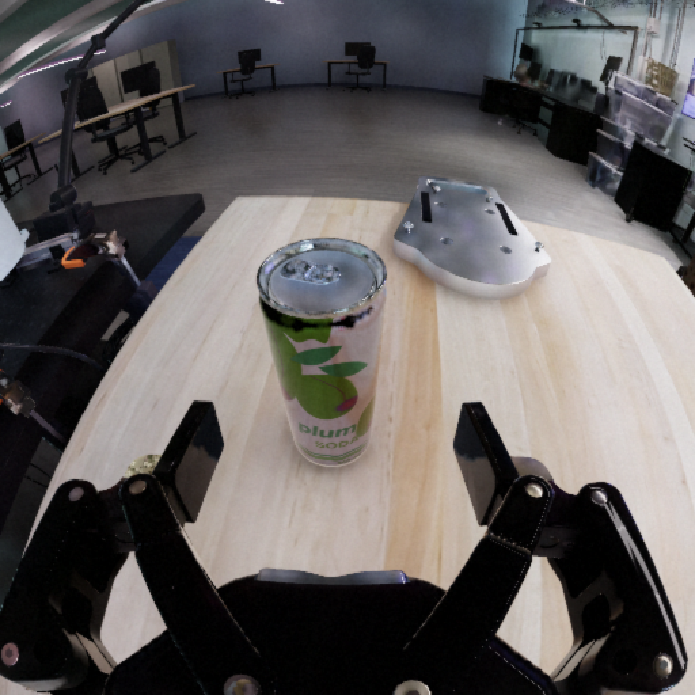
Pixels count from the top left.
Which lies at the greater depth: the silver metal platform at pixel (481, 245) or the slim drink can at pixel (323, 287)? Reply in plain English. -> I'd go with the silver metal platform.
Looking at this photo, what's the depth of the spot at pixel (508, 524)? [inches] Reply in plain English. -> Around 2.6 inches.
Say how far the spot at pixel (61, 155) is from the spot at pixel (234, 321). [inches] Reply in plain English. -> My estimate is 18.2 inches.
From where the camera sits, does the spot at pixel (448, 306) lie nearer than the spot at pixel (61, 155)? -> Yep.
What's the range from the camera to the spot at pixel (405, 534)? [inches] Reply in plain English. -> 7.5 inches.
